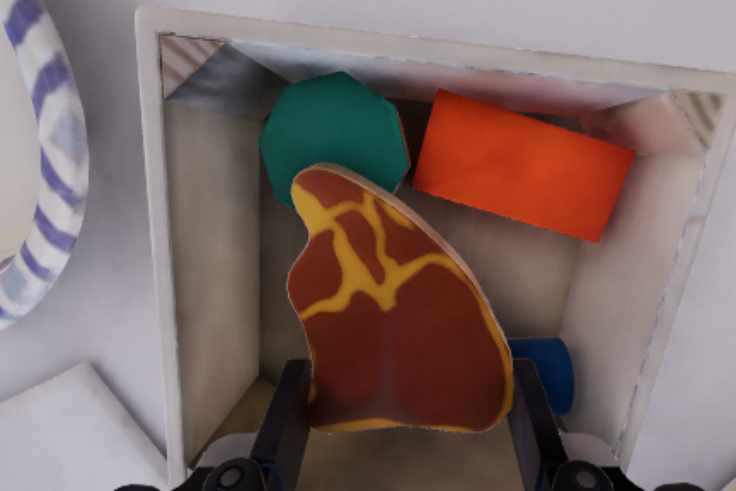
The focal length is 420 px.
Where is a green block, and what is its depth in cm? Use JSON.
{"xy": [343, 115], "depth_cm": 10.8}
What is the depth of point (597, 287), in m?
0.140
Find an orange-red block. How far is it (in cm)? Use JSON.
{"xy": [494, 150], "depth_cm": 12.0}
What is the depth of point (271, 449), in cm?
9.8
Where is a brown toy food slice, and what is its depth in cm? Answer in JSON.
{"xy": [404, 353], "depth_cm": 12.1}
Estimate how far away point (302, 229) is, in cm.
15.7
